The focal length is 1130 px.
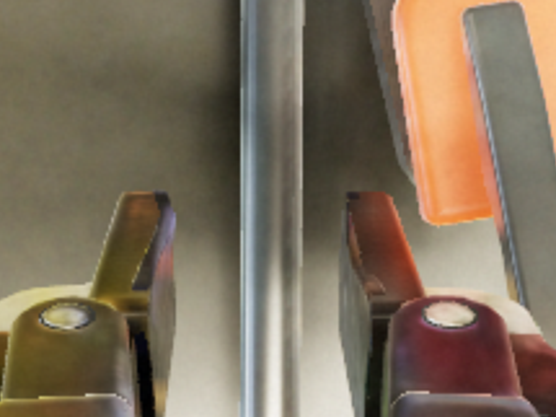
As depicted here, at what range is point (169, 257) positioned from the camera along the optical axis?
0.465 feet

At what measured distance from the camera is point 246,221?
184mm

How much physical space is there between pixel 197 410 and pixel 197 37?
0.209 ft

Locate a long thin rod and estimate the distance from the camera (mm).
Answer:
[259, 128], 182 mm

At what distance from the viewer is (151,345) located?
0.127 m

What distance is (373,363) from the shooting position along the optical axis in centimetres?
12.5

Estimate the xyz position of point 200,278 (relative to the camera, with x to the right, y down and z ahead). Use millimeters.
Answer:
(-13, 12, 193)

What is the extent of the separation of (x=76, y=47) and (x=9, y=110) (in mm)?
16

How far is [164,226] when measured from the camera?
0.467 ft

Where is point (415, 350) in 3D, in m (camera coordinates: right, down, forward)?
(0.013, 0.014, 0.109)

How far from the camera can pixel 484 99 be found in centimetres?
15.8

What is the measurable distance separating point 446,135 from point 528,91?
1.4 centimetres

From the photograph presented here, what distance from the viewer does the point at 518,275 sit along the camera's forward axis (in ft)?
0.513

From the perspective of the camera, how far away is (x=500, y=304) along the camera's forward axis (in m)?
0.130
